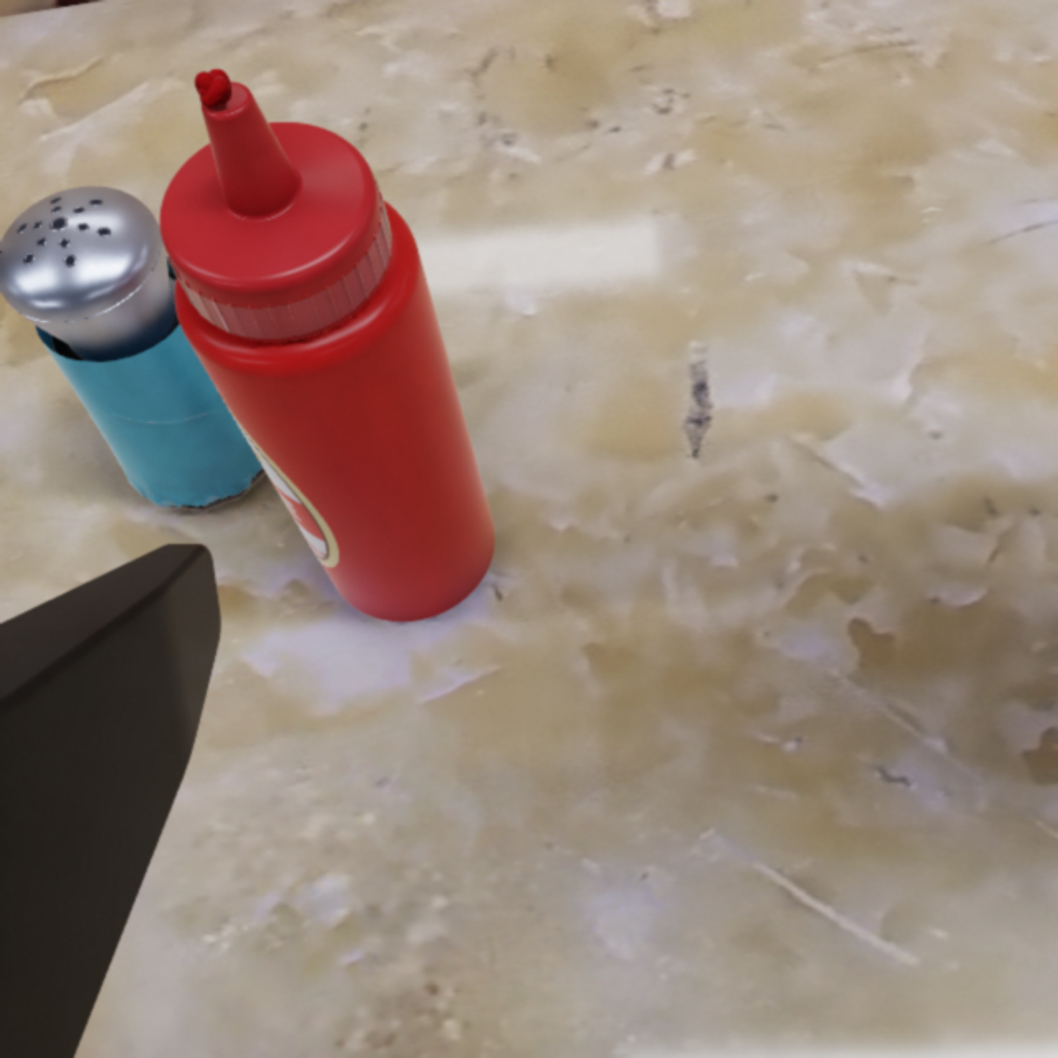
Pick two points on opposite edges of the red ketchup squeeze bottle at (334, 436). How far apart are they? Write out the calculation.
Physical size: about 4.4 cm
Edges: (261, 464), (457, 390)
Size in the image = sqrt((457 - 261)^2 + (464 - 390)^2) = 210 px
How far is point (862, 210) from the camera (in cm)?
34.6
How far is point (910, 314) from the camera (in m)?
0.325
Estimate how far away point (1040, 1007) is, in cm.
23.7
